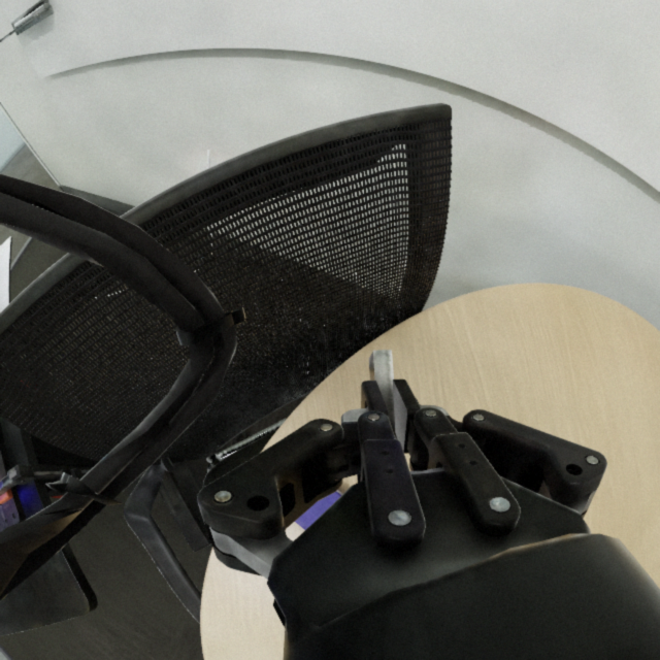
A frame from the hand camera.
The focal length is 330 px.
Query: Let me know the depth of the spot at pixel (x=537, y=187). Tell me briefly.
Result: The spot at pixel (x=537, y=187) sits 48.6 cm from the camera.
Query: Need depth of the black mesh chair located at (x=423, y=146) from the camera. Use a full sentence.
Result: The camera sees the black mesh chair located at (x=423, y=146) at a depth of 23.1 cm.
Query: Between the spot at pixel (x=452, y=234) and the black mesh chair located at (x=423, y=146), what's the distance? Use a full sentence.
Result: In the real scene, the spot at pixel (x=452, y=234) and the black mesh chair located at (x=423, y=146) are separated by 52.7 cm, point to point.
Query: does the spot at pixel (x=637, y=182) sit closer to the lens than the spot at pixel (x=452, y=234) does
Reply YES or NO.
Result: YES.
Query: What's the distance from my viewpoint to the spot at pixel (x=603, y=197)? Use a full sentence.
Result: The spot at pixel (x=603, y=197) lies at roughly 41.6 cm from the camera.
